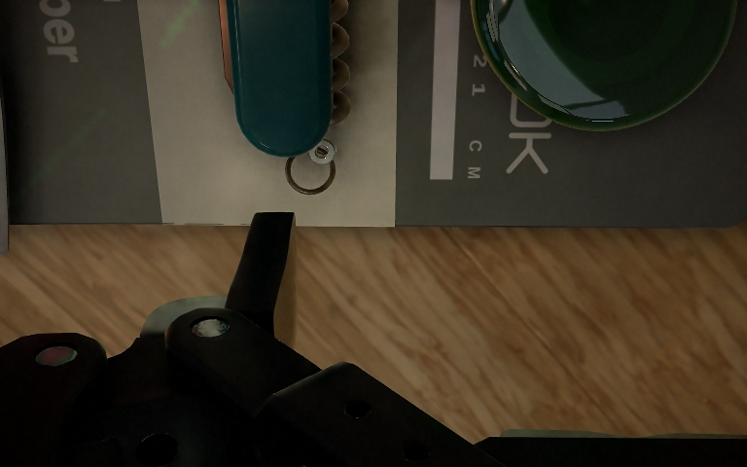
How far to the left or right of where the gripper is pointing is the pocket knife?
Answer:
1.7 in left
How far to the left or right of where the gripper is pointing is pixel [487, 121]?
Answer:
0.1 in left
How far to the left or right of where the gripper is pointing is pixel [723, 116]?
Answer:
1.9 in right
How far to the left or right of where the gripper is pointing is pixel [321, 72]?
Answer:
1.5 in left
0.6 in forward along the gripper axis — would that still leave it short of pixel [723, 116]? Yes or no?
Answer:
yes
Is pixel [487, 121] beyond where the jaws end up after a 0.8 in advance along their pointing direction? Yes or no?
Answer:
yes
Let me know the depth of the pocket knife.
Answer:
6.9 in
